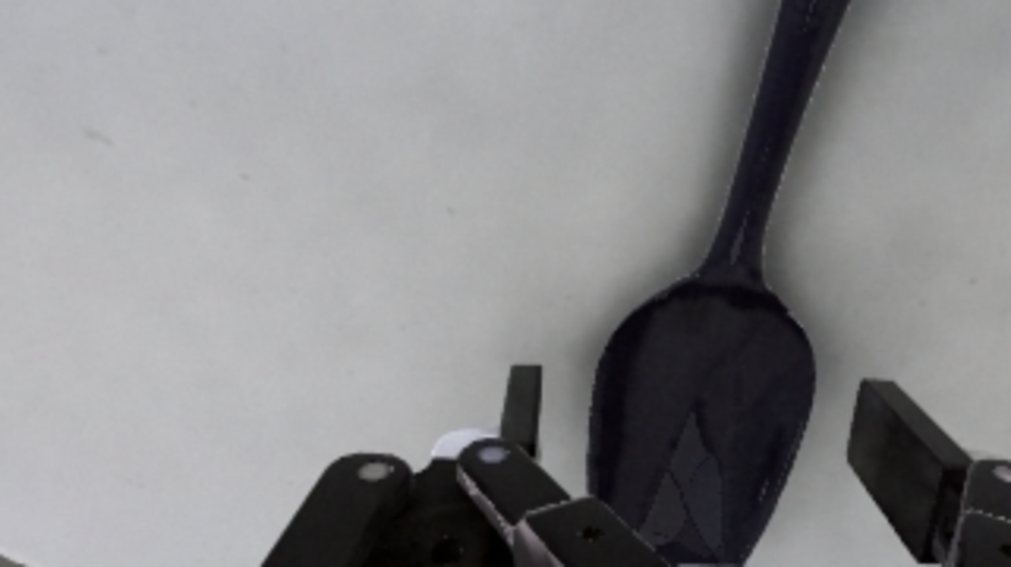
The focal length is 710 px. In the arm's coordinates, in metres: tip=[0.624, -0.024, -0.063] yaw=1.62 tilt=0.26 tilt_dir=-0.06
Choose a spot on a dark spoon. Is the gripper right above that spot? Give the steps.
Dark spoon: pixel (735, 398)
Where the gripper would land: (685, 358)
Offset right in the image: about 0.015 m
Offset up in the image: about -0.010 m
Image right, in the arm's axes = (cos(yaw), sin(yaw)) = (cos(1.62), sin(1.62)) = (-0.049, 0.999)
Image up, in the arm's axes = (-sin(yaw), cos(yaw)) = (-0.999, -0.049)
Move = offset right * image right + offset up * image up = 0.015 * (-0.049, 0.999) + (-0.010) * (-0.999, -0.049) = (0.009, 0.015) m
Goal = tip + move = (0.624, -0.024) + (0.009, 0.015) = (0.633, -0.009) m
Distance to move = sqrt(0.009^2 + 0.015^2) = 0.017 m
Lined up (within 0.02 m)? 0.017 < 0.02, so yes
